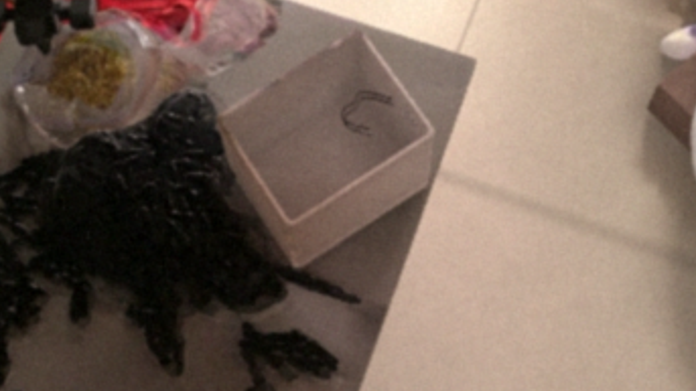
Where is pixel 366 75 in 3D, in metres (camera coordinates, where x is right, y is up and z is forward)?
(0.030, 0.198, 2.357)

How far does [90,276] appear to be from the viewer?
2331 mm

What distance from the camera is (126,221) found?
2.314 metres

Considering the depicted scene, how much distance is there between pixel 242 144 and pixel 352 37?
269 mm

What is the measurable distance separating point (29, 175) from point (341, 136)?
0.529 meters

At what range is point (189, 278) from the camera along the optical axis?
2324 millimetres

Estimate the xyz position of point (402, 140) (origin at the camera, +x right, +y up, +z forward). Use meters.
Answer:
(0.091, 0.092, 2.377)

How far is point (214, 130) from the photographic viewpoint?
7.859 ft

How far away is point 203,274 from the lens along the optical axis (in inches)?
91.53

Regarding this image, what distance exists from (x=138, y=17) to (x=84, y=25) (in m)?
0.171

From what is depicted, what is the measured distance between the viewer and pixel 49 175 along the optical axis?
94.08 inches

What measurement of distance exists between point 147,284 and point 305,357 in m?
0.284

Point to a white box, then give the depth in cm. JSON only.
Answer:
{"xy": [311, 142], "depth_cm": 241.5}

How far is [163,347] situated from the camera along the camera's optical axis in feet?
7.541

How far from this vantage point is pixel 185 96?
2.419 m
